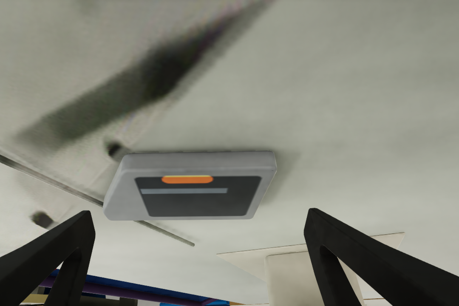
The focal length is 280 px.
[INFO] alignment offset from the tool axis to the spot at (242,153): Right by 20 mm and up by 19 mm
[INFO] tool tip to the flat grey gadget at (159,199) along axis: 32 mm
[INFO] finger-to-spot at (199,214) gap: 56 mm
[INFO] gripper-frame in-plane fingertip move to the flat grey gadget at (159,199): Left by 21 mm and down by 14 mm
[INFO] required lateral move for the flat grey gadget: Left
